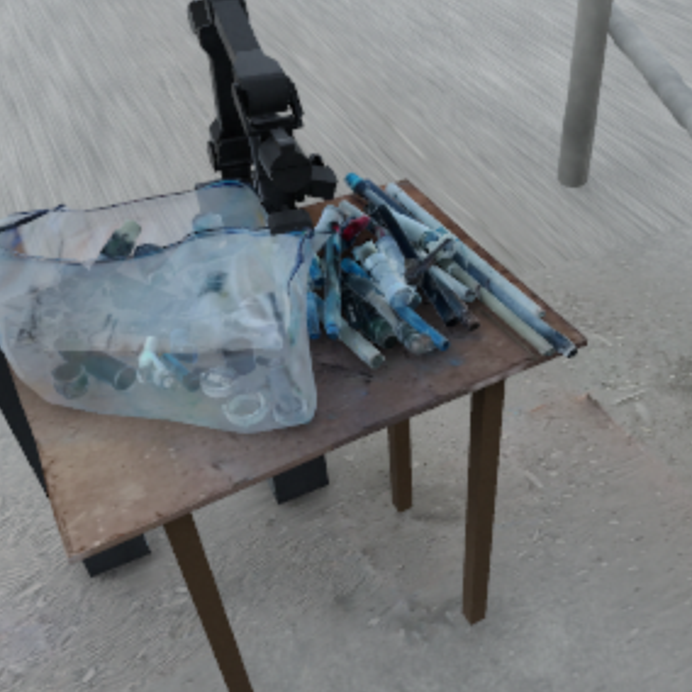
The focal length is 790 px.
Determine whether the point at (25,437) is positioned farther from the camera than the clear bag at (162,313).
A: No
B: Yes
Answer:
B
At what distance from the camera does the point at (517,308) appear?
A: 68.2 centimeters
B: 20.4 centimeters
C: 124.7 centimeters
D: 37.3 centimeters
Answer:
C
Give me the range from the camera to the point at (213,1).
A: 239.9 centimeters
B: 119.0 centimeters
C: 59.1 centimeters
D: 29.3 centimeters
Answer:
B
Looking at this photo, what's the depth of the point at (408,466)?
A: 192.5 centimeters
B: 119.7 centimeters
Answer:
A
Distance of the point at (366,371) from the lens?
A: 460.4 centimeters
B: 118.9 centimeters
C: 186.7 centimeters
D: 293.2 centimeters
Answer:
B
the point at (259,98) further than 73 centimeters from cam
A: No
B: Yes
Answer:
B
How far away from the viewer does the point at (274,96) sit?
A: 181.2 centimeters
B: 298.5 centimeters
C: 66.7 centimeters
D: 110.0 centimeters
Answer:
D
